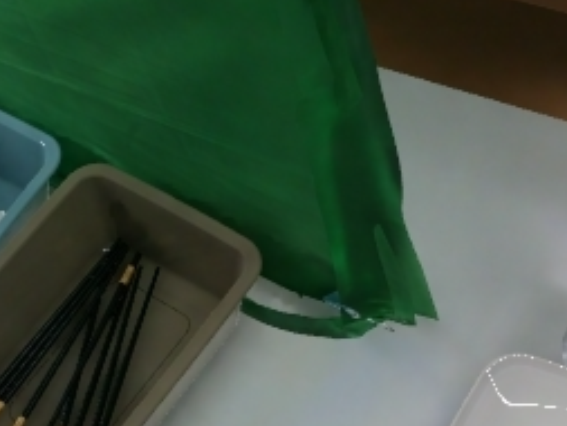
At what distance from the camera does the brown bin at pixel 81,225 appear? Roughly is fine. Don't use digits.
=> One hundred thirty-four centimetres
please estimate depth for pixel 498,301
Roughly is fine. Don't use digits.
=> One hundred twenty-nine centimetres
distance camera pixel 489,1
Roughly is fine. Don't use digits.
=> One hundred twenty-nine centimetres
